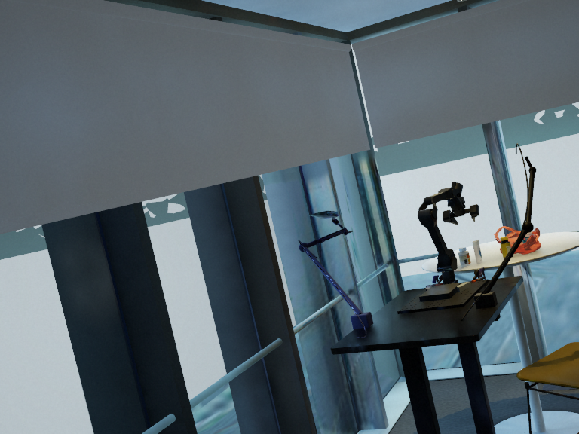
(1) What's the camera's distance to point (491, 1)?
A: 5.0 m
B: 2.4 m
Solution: A
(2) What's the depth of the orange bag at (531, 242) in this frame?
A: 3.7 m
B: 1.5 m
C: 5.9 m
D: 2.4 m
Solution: A
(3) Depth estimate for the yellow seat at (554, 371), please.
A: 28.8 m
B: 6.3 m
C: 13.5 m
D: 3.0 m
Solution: D
